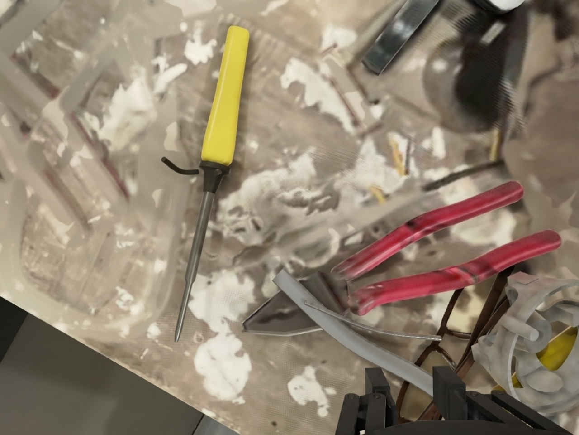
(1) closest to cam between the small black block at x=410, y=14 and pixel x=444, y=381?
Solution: pixel x=444, y=381
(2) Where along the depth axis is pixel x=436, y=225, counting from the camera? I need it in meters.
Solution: 0.265 metres
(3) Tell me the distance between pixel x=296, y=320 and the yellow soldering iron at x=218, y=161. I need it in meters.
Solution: 0.119 metres
